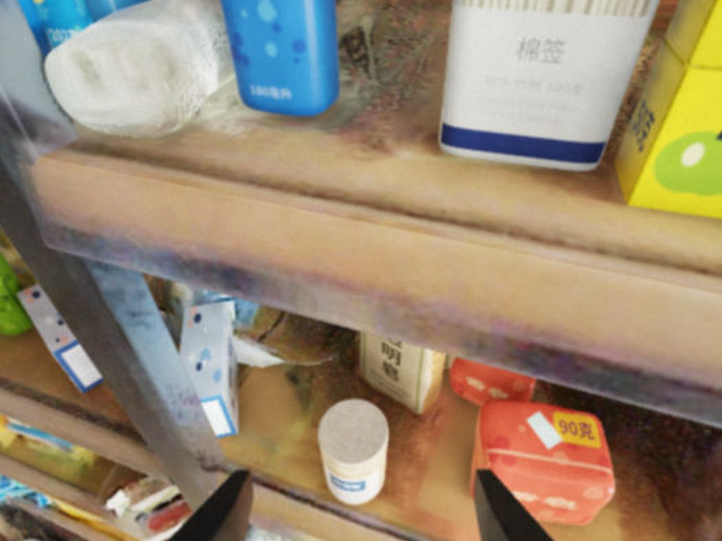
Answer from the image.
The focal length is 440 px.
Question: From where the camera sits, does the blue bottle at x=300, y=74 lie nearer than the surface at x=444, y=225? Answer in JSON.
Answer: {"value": false}

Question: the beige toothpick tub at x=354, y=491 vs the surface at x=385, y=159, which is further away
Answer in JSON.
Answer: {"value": "beige toothpick tub at x=354, y=491"}

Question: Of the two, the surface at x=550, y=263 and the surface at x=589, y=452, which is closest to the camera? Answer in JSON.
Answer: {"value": "surface at x=550, y=263"}

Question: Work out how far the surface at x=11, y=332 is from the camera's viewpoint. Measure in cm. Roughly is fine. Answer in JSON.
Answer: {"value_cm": 46}

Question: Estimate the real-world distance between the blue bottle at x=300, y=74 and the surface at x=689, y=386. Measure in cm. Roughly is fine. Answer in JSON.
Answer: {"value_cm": 17}

